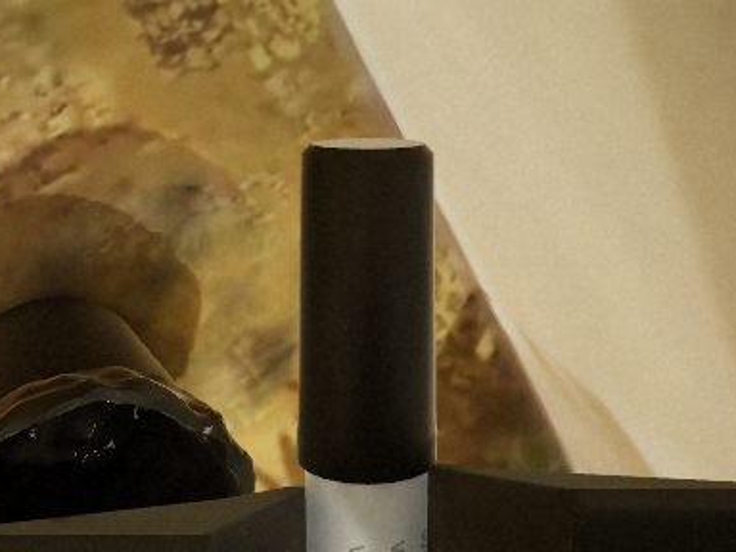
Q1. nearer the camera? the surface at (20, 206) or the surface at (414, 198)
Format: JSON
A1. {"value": "surface at (414, 198)"}

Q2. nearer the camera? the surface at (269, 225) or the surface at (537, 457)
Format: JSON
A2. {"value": "surface at (269, 225)"}

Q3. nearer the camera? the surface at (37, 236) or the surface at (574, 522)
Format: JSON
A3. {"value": "surface at (574, 522)"}

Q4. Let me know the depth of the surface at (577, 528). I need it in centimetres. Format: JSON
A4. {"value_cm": 6.4}

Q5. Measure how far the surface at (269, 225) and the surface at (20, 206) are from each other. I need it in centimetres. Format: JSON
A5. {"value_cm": 25.0}

